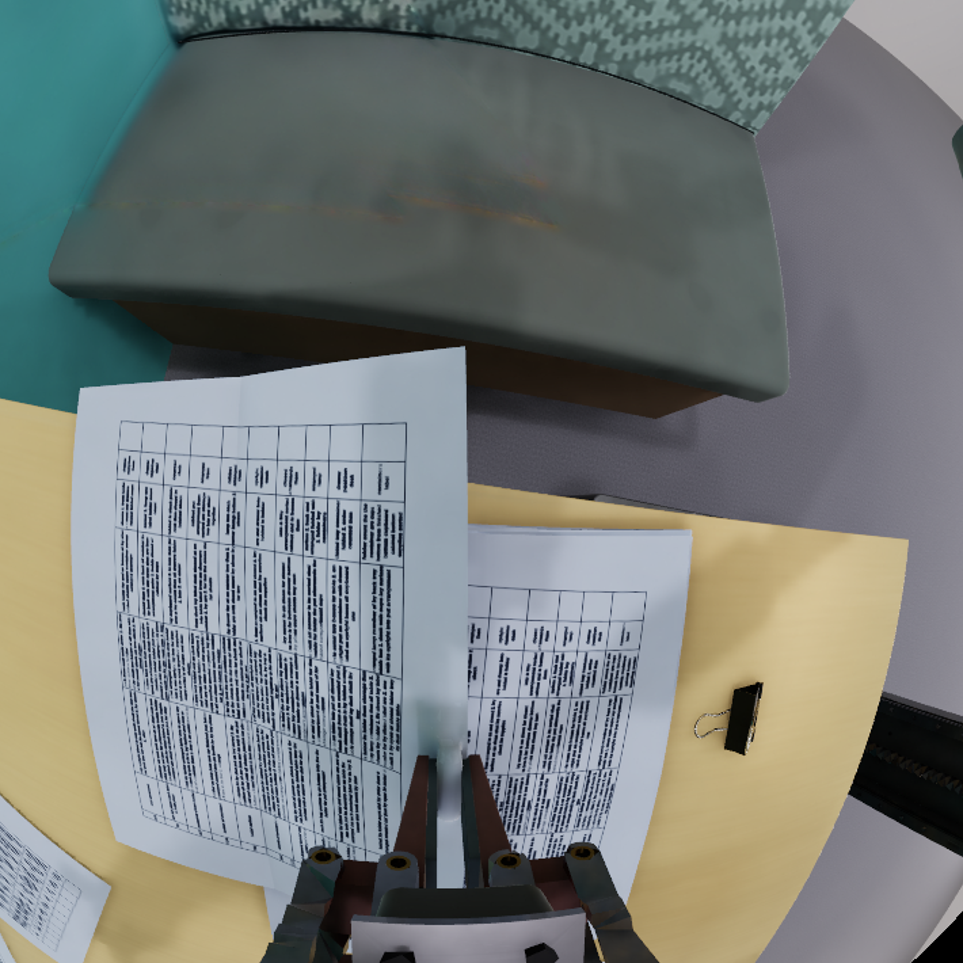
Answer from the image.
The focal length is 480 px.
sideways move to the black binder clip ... Right by 17.3 centimeters.
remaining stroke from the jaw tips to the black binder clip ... 6.9 centimeters.
